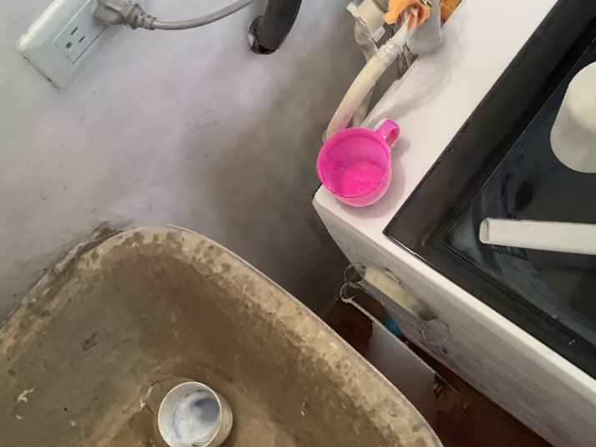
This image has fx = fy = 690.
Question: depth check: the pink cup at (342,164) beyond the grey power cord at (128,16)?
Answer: Yep.

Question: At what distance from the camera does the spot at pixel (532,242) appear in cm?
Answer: 72.0

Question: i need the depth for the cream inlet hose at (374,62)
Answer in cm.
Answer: 70.8

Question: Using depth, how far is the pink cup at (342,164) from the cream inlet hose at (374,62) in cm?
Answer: 13.1

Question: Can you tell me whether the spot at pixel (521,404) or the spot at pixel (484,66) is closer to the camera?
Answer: spot at pixel (484,66)

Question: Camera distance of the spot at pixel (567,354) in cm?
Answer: 69.2

